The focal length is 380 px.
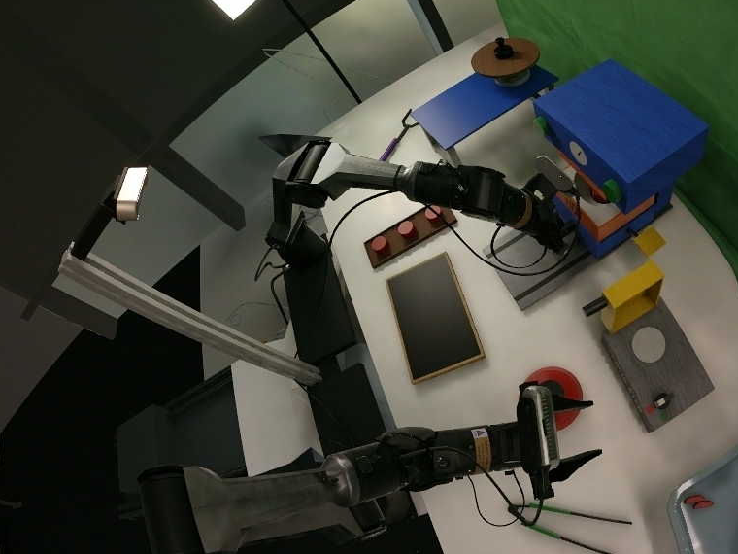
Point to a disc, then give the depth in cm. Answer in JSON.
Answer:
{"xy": [503, 68], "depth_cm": 66.3}

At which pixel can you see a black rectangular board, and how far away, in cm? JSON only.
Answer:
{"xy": [432, 348], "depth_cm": 66.3}

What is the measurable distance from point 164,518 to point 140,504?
103.4 cm

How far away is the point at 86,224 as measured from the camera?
0.361 metres

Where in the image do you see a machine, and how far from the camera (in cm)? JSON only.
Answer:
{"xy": [631, 159], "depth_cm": 38.8}

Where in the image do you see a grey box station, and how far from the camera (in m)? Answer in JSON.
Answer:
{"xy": [662, 383], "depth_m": 0.418}

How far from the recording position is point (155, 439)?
0.903m

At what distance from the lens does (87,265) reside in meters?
0.371

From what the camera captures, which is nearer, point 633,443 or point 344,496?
point 344,496

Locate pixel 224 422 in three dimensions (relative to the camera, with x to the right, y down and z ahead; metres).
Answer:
(-0.379, 0.381, 0.893)

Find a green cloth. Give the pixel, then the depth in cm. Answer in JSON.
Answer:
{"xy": [737, 266], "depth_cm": 43.2}

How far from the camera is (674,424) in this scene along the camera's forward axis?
16.18 inches

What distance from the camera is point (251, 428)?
806 millimetres

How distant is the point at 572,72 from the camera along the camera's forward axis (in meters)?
0.700

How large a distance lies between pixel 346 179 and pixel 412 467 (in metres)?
0.378

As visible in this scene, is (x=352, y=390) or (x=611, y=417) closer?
(x=611, y=417)

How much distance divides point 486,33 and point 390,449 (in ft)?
4.148

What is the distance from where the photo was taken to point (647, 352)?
448 mm

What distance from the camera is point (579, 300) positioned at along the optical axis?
57.9 cm

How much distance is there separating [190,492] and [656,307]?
2.120 feet

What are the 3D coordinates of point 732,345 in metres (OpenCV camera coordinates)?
(0.586, 0.111, 0.400)

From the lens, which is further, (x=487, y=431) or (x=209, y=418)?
(x=209, y=418)
